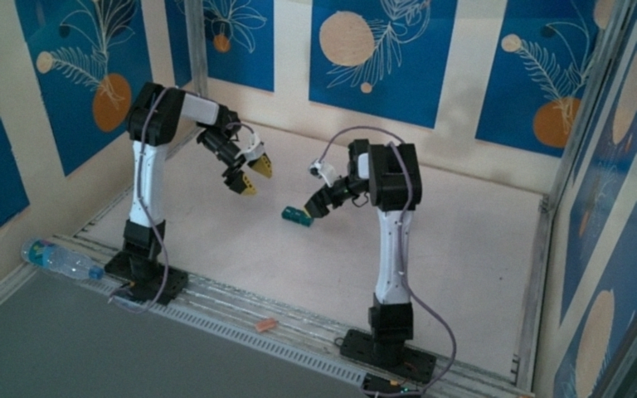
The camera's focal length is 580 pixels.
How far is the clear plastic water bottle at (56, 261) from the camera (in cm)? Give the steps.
Real span ≈ 6.2 cm
Edge pixels: (53, 271), (62, 246)
Apparent span = √((62 − 53)² + (271 − 246)²) = 27 px
Distance from the camera = focal length × real span ÷ apparent span = 580 × 6.2 ÷ 27 = 133.2 cm
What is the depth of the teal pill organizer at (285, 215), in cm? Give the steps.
Real span ≈ 8.9 cm
Edge pixels: (282, 211), (313, 221)
Apparent span = √((313 − 282)² + (221 − 211)²) = 33 px
Distance from the camera = focal length × real span ÷ apparent span = 580 × 8.9 ÷ 33 = 156.4 cm
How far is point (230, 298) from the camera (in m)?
1.386
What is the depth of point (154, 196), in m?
1.314
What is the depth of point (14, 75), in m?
1.295
